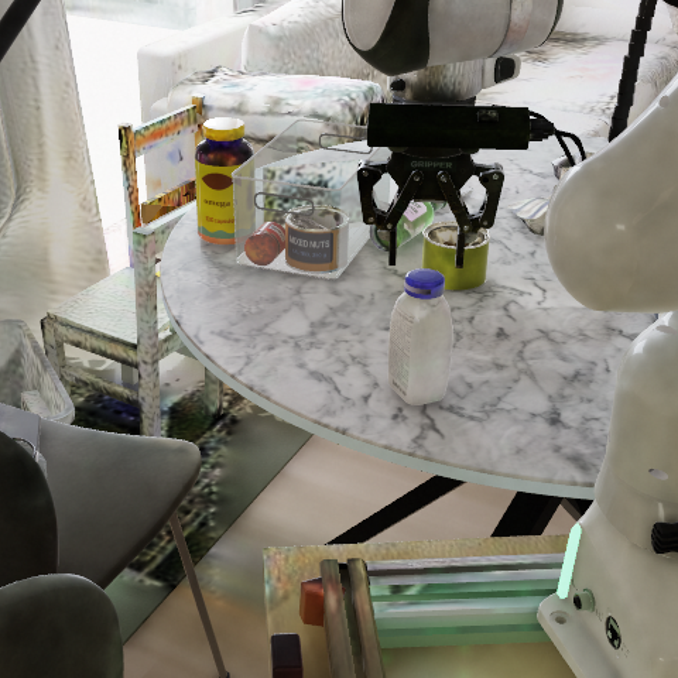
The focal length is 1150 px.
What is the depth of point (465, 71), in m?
1.020
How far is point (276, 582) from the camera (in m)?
0.999
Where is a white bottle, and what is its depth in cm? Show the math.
Location: (420, 348)
Edge pixels: (417, 405), (422, 299)
Size in pixels = √((422 - 417)² + (405 - 299)²) = 106 px
True size ≈ 11.5 cm
Distance from the camera = focal length · true size / size in pixels = 1150 · 11.5 / 106 = 124.8 cm
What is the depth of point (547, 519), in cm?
161.1
